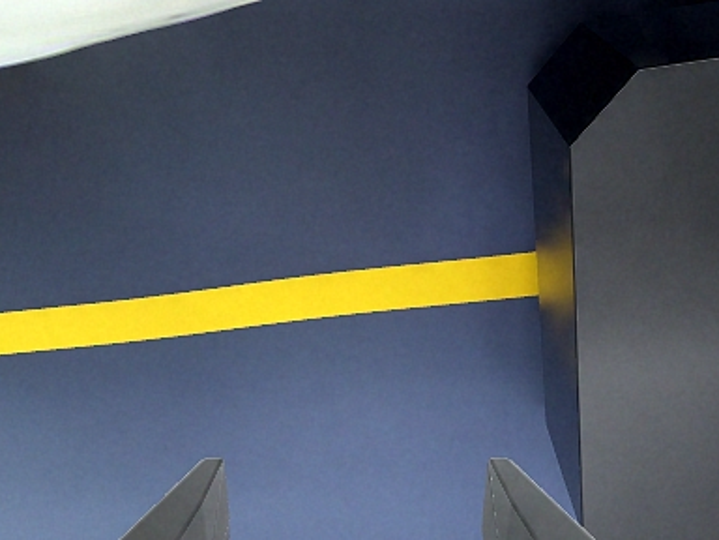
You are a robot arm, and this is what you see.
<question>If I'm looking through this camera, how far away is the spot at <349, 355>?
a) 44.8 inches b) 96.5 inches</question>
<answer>a</answer>
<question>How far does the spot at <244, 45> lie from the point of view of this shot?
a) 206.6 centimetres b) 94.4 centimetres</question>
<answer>b</answer>
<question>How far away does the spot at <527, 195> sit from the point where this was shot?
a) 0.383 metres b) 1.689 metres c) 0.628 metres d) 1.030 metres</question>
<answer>d</answer>
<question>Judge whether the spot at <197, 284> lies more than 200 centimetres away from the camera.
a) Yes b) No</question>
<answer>b</answer>
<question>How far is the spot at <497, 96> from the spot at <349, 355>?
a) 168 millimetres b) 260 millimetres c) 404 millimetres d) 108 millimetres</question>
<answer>c</answer>
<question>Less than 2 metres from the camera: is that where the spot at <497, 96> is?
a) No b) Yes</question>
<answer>b</answer>
